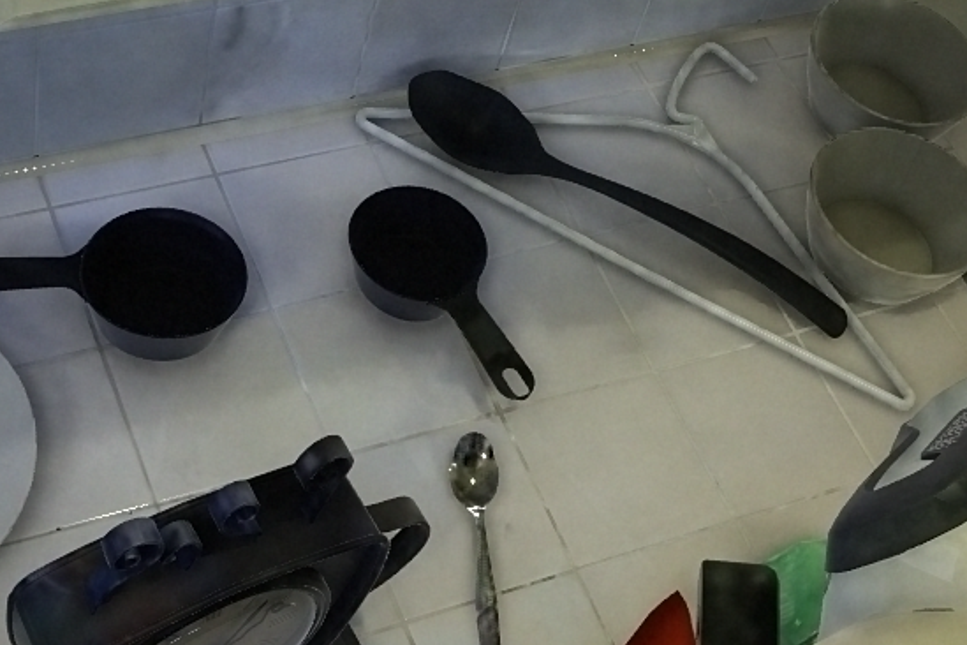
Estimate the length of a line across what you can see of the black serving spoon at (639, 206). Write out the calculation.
True size ≈ 32.9 cm
Edges: (407, 90), (843, 308)
Size in the image = √((843 - 407)² + (308 - 90)²) = 487 px
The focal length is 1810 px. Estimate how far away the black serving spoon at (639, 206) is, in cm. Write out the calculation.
Distance = focal length × true size / size in the image = 1810 × 32.9 / 487 = 122.3 cm
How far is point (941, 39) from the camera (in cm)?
134.4
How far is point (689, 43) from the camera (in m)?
1.360
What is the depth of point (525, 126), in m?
1.254
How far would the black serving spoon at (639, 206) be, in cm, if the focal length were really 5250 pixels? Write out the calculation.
Distance = focal length × true size / size in the image = 5250 × 32.9 / 487 = 354.7 cm
